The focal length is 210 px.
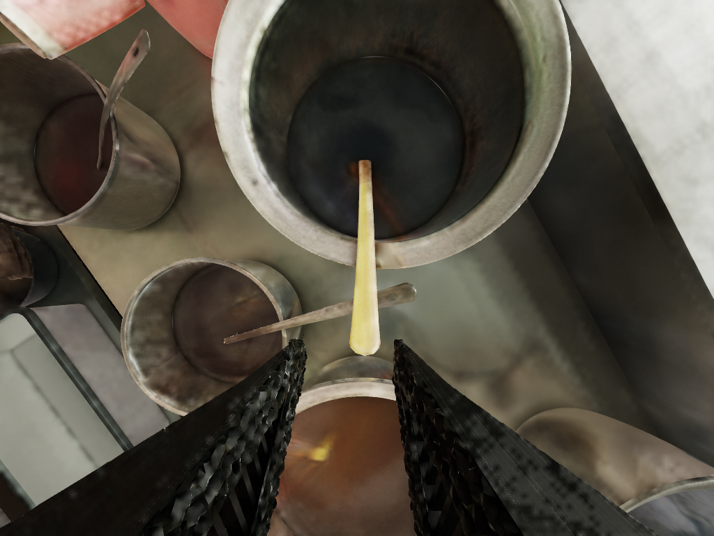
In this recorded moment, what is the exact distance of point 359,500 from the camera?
0.237 meters

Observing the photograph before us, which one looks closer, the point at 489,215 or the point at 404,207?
the point at 489,215

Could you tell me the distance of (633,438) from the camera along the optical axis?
0.233 meters

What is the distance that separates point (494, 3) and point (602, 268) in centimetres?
30.3

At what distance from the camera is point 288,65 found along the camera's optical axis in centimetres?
20.7

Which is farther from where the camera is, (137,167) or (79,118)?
(79,118)

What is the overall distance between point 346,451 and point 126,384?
2.693 ft

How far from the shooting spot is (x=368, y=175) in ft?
0.745

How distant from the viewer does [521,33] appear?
160 millimetres

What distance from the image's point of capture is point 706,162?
0.170 m

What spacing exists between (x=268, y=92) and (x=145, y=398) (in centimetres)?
94.8

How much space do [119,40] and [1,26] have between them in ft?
0.533

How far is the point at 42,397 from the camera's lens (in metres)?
0.682

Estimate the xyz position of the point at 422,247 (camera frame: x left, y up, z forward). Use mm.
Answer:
(-54, 17, 172)

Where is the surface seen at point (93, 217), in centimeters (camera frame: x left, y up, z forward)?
(29.6, 5.7, 23.7)

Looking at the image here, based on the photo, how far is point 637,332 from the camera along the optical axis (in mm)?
267

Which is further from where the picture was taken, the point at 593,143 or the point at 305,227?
the point at 593,143
